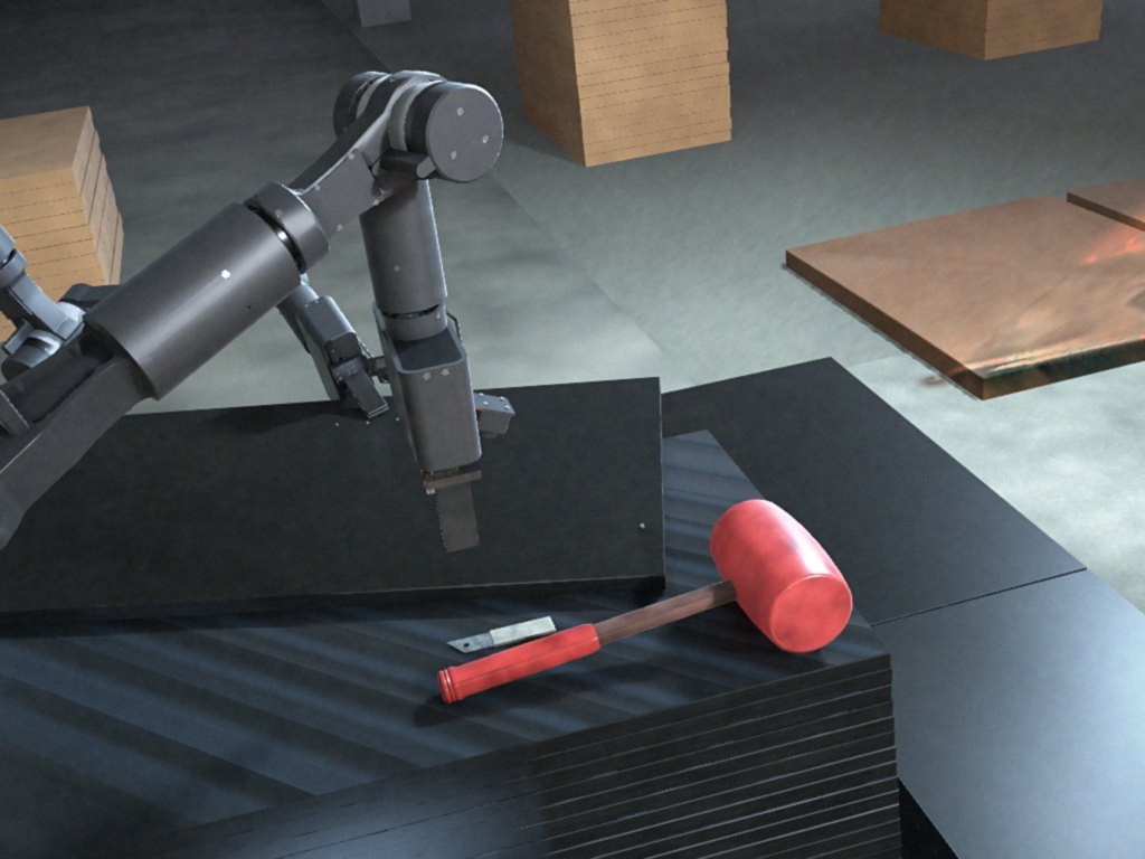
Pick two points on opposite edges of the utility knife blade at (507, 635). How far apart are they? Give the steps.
Actual size ~ 7.7 cm
Edge pixels: (456, 648), (552, 624)
Size in the image = sqrt((552 - 456)**2 + (648 - 624)**2) = 99 px
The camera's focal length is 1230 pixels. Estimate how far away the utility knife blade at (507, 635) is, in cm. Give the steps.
Distance from the camera = focal length * actual size / size in the image = 1230 * 7.7 / 99 = 95.7 cm
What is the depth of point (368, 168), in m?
0.72
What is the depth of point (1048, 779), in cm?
118.9
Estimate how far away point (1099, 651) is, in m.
1.34
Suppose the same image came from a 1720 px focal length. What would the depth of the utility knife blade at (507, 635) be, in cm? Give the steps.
Distance from the camera = focal length * actual size / size in the image = 1720 * 7.7 / 99 = 133.8 cm
